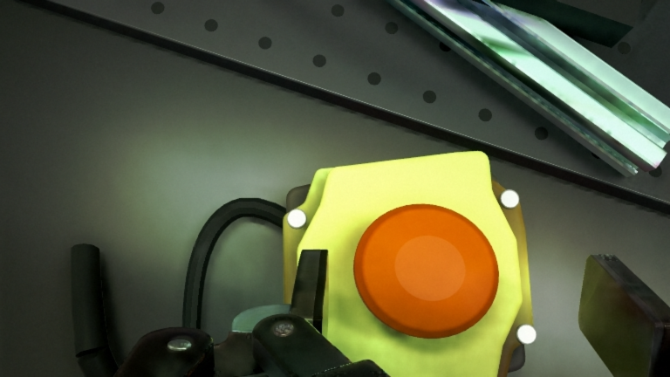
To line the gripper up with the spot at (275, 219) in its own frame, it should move 54 millimetres to the left and 13 millimetres down.
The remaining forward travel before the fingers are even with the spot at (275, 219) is 86 millimetres.
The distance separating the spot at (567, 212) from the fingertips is 127 millimetres.
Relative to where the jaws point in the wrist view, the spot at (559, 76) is 45 millimetres up.
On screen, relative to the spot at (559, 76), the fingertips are lower.
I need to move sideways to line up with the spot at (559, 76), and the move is 60 millimetres to the right.
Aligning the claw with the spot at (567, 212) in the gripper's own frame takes 73 millimetres to the right and 16 millimetres down.
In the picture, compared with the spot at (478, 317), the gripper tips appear higher.
